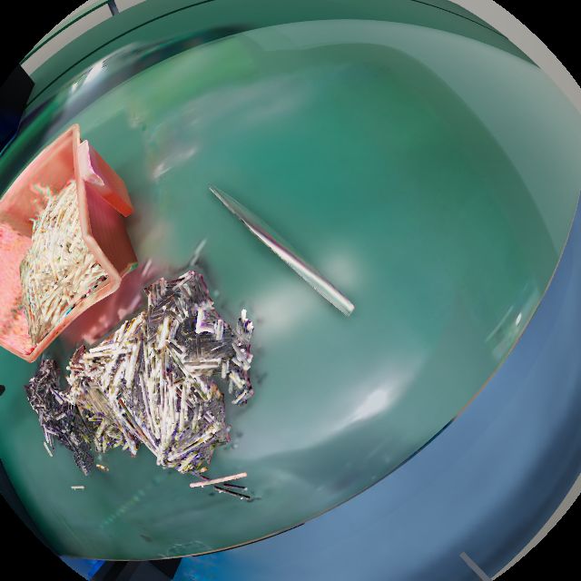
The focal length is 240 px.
how much further is the surface at <379, 80> than the surface at <442, 352> from the cam
Measure in inches.
roughly 1.7 in
Tell me how far it is between the orange container located at <62, 161> and the surface at <442, 352>. Measure in inches.
roughly 12.1 in
Camera-to-orange container located at <62, 161> range (inches)?
roughly 4.1 in
